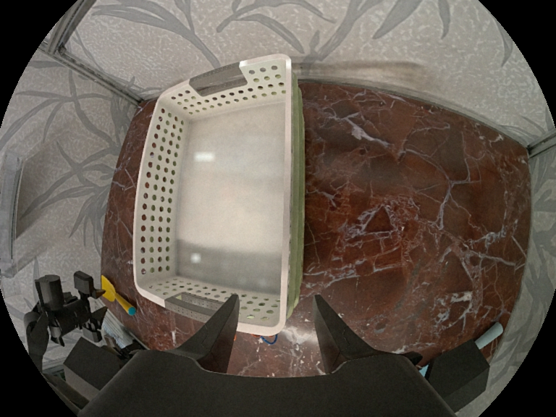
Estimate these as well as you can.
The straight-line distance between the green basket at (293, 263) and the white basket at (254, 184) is 4.8 inches.
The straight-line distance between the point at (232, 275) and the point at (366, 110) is 13.3 inches.
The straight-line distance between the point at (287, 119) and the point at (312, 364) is 14.3 inches.
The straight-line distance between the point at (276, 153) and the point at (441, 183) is 10.4 inches.
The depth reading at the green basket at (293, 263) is 7.2 inches.
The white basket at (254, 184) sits 10.2 inches from the camera.
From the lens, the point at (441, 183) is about 9.5 inches away.
